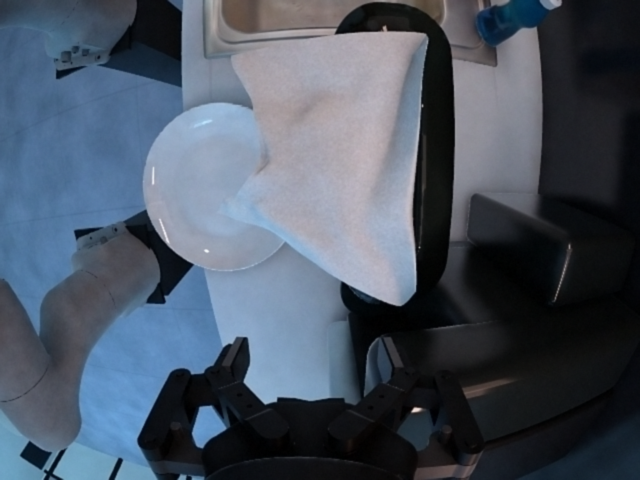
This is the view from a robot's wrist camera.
- depth reading for point (157, 116): 1.168 metres.
- depth reading for the blue dish soap bottle at (513, 16): 0.256 metres.
- depth reading for point (365, 356): 0.403 metres.
- depth reading for the white sheet at (321, 141): 0.211 metres.
- depth reading for point (535, 111): 0.398 metres.
